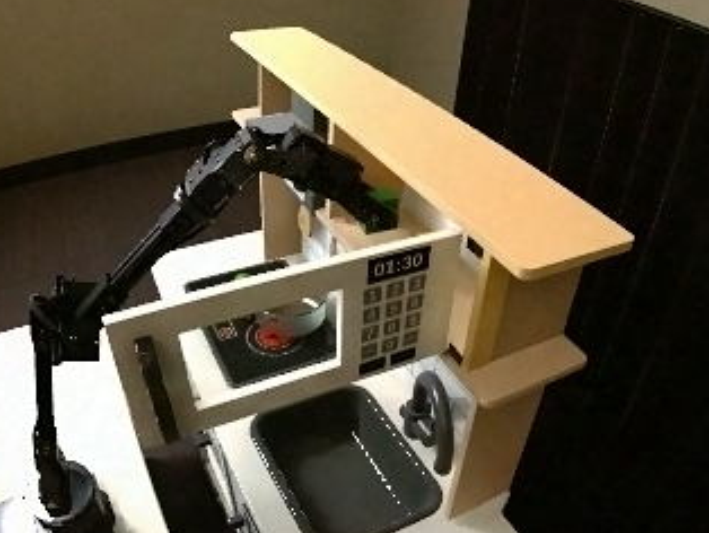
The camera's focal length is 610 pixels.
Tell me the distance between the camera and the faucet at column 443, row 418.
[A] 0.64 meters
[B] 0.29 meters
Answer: A
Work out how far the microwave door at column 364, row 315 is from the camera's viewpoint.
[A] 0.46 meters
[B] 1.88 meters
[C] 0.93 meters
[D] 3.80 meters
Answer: A
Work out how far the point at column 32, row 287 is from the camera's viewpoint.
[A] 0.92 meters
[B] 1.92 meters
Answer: B
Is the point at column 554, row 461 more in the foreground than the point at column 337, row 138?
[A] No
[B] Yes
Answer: A
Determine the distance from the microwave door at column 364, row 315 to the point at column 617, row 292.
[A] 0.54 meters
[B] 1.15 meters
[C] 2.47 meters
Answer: B
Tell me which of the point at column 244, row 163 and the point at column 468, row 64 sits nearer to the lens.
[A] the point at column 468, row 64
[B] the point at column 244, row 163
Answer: B
